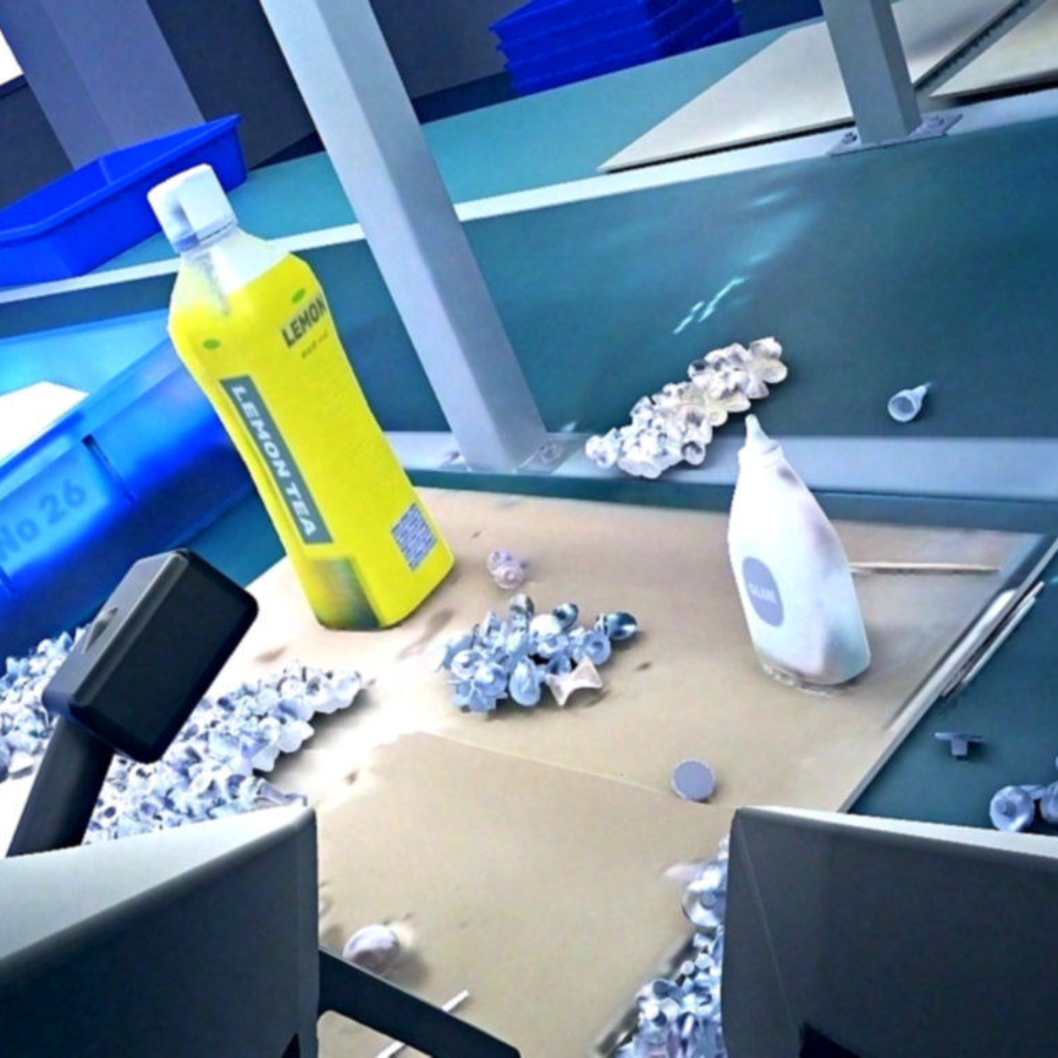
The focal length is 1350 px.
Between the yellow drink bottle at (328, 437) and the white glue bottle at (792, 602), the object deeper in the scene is the yellow drink bottle.
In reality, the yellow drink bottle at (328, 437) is 0.06 m wide.
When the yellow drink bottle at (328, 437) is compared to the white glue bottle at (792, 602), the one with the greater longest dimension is the yellow drink bottle.
